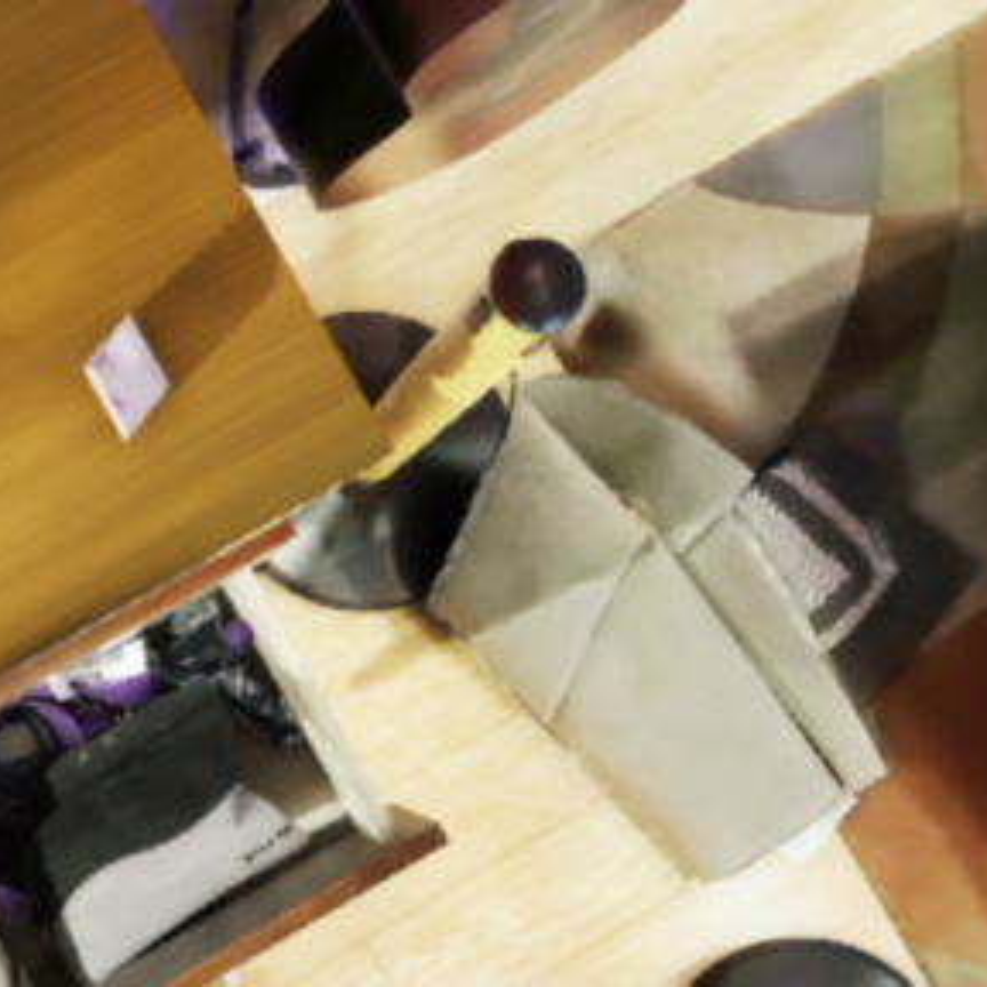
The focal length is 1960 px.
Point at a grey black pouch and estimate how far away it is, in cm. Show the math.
Position in the image: (121, 841)
Edge pixels: (34, 897), (236, 772)
Size in pixels = sqrt((236 - 34)^2 + (897 - 772)^2) = 238 px
Physical size: about 17.0 cm
Distance = focal length * physical size / size in pixels = 1960 * 17.0 / 238 = 140.0 cm
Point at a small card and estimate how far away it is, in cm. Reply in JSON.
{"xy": [128, 361], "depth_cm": 78.7}
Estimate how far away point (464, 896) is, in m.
2.277
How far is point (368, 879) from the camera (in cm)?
131.4
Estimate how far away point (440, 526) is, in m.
2.273
